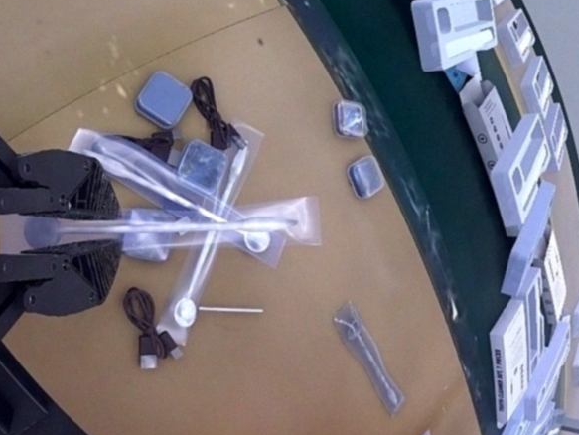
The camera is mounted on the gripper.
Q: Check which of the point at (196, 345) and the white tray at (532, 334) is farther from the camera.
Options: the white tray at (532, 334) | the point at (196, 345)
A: the white tray at (532, 334)
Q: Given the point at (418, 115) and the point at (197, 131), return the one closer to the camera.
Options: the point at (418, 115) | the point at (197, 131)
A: the point at (197, 131)
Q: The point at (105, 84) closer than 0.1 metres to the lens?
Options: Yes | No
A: No
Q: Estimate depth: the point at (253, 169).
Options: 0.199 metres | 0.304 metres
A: 0.304 metres
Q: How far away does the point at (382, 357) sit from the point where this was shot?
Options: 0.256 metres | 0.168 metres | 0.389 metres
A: 0.389 metres
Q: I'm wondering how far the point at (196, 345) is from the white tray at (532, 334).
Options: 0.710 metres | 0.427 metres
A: 0.710 metres
